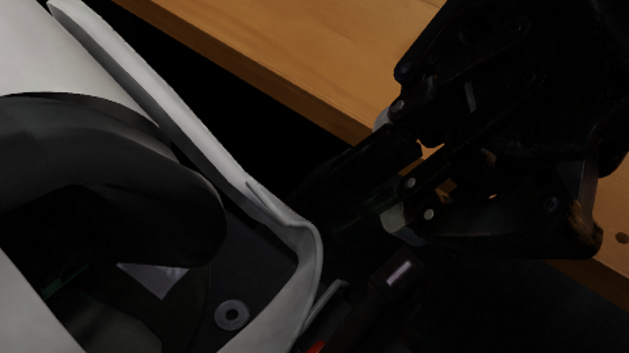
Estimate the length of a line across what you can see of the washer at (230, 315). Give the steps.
Real size ≈ 2.0 cm
Opposite edges: (214, 315), (249, 315)
Size in pixels = 249 − 214 = 35 px
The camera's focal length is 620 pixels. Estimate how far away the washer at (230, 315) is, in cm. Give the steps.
Distance = focal length × real size ÷ size in pixels = 620 × 2.0 ÷ 35 = 35.4 cm
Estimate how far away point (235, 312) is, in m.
0.358
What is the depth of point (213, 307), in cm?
36.0
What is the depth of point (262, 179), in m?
1.363
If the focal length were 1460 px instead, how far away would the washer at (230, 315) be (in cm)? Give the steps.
Distance = focal length × real size ÷ size in pixels = 1460 × 2.0 ÷ 35 = 83.4 cm
